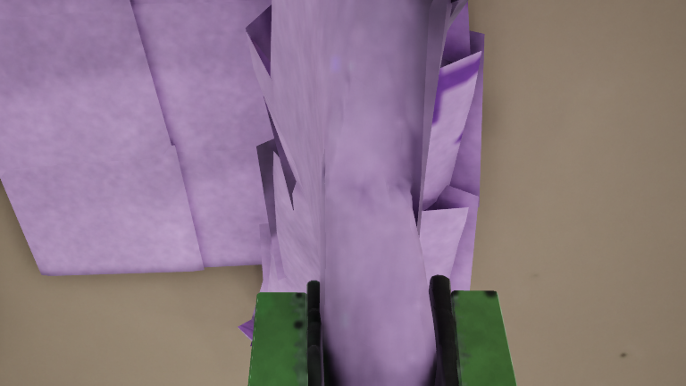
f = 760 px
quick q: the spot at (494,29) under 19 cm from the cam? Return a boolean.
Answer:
False
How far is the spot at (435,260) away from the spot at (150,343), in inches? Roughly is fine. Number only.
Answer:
8
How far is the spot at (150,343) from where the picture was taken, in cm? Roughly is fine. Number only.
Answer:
43
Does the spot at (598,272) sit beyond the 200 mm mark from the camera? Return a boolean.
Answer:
True
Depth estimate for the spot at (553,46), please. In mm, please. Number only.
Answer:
307
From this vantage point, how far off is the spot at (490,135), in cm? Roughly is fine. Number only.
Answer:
33
